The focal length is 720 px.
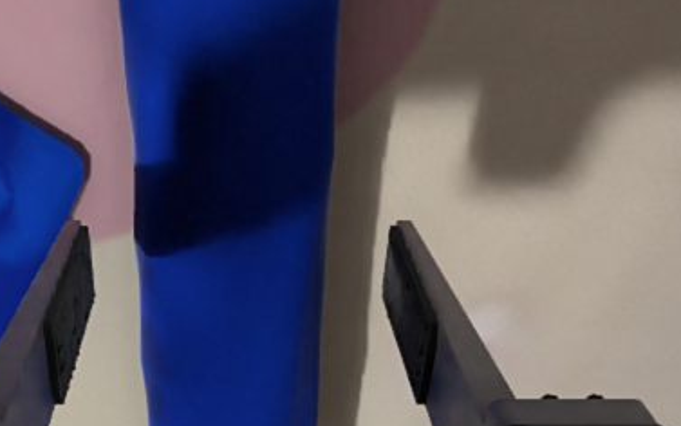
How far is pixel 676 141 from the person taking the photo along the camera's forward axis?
27.2 centimetres

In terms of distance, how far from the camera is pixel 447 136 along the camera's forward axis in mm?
247

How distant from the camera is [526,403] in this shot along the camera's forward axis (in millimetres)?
130

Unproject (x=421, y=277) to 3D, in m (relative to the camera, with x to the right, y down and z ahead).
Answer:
(0.018, 0.015, 0.175)

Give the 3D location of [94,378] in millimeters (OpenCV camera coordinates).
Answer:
(-91, 62, 258)

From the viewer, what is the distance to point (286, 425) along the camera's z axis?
236 millimetres

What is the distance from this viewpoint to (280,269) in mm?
207

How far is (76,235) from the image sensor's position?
0.588 feet

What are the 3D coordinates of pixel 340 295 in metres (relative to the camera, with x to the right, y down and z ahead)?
(-0.001, 0.030, 0.268)

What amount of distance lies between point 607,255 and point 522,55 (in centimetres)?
9.0

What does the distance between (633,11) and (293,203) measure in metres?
0.133

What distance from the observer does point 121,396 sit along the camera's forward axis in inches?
10.44

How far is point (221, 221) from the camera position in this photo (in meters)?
0.191

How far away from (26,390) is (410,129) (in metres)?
0.151

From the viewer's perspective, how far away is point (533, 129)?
0.254 metres
